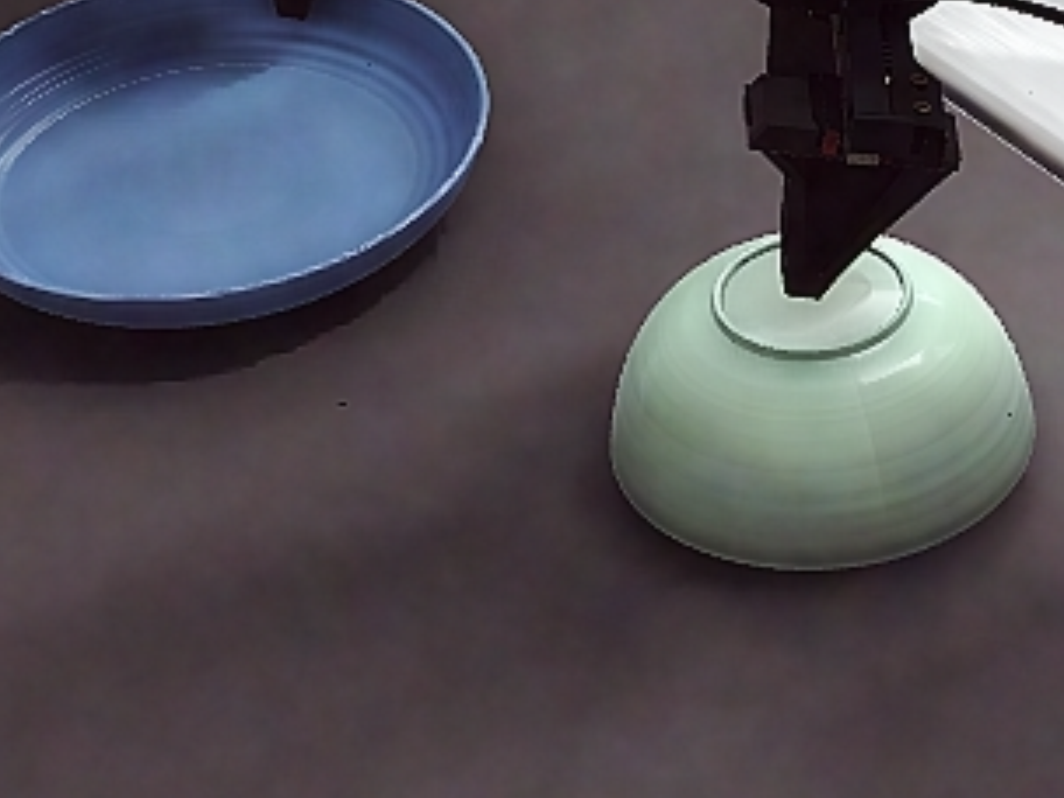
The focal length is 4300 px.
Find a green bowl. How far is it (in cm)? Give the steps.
Location: (936, 439)
Edge pixels: (616, 402), (1032, 402)
Size in the image = 1032 − 616 = 416 px
True size ≈ 13.0 cm
Distance = focal length × true size ÷ size in the image = 4300 × 13.0 ÷ 416 = 134.4 cm
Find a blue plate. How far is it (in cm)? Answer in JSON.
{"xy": [141, 113], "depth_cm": 151.1}
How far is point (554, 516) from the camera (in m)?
1.341
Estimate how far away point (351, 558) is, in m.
1.329
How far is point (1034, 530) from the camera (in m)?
1.328
